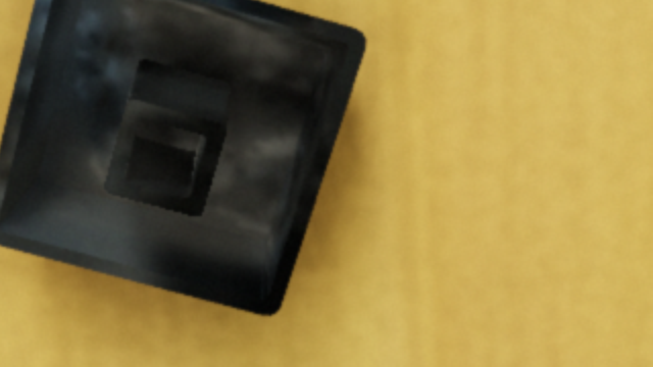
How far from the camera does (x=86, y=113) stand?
8.9 centimetres

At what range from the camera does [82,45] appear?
8.8 cm

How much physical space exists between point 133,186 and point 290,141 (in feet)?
0.039

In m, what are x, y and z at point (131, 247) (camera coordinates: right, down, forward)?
(-0.011, 0.004, 0.089)

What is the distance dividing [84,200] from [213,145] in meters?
0.012

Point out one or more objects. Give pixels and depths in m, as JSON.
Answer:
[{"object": "keycap", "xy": [129, 162], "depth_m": 0.085}]

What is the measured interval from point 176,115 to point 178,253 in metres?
0.012

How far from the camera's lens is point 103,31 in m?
0.087

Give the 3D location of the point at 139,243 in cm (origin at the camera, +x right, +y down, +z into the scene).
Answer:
(-1.1, 0.4, 8.9)

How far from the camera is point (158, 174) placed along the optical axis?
85mm

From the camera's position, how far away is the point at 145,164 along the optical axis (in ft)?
0.282

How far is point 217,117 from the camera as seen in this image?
8.2cm

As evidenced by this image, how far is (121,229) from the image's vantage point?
90 millimetres

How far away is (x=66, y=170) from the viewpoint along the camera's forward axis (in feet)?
0.296
